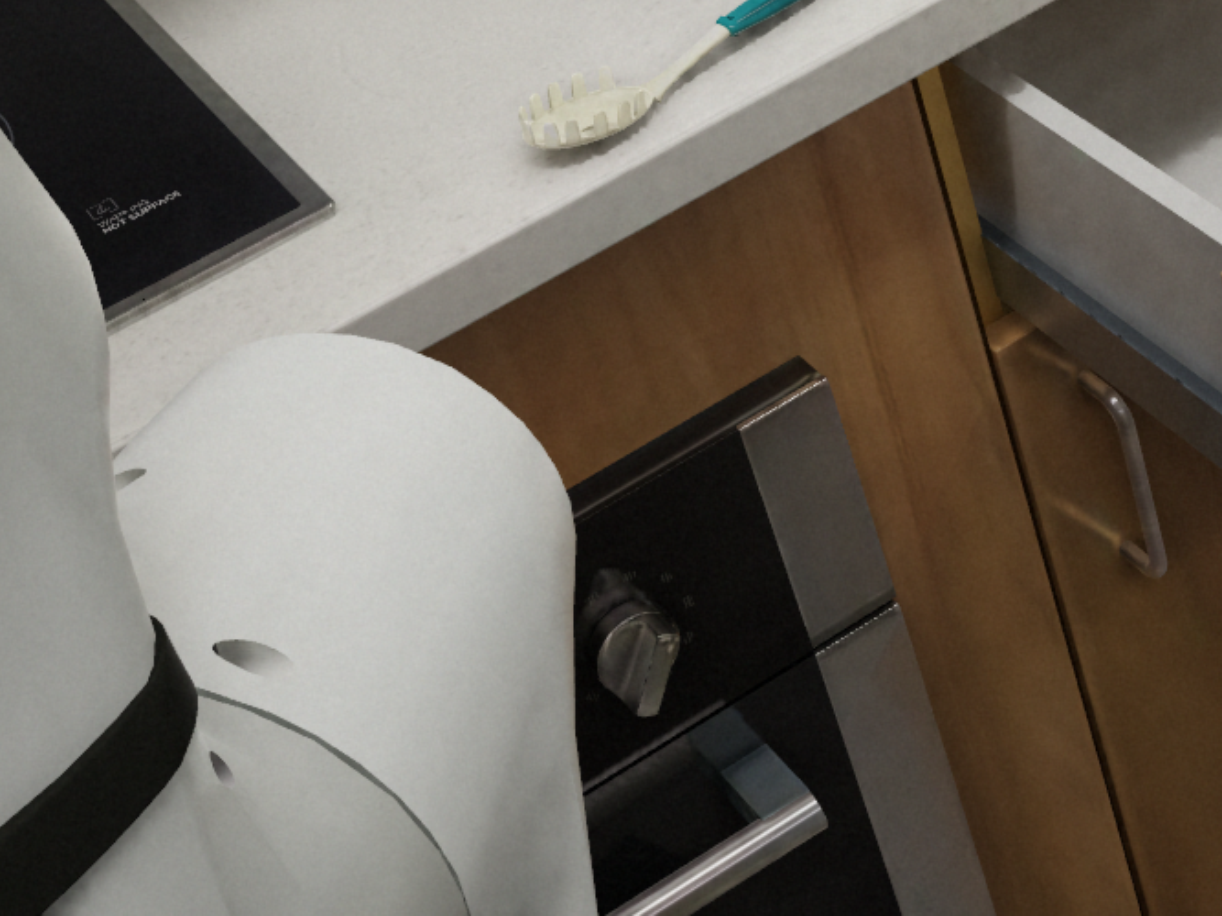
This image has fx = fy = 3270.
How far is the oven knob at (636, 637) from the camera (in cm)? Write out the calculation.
Actual span ~ 4.0 cm
Edges: (617, 695), (648, 601)
Span in pixels = sqrt((648 - 617)**2 + (695 - 601)**2) = 99 px
Depth = focal length * actual span / span in pixels = 3270 * 4.0 / 99 = 132.1 cm
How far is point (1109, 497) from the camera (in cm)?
148.9
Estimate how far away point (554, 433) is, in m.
1.317
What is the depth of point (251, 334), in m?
1.228
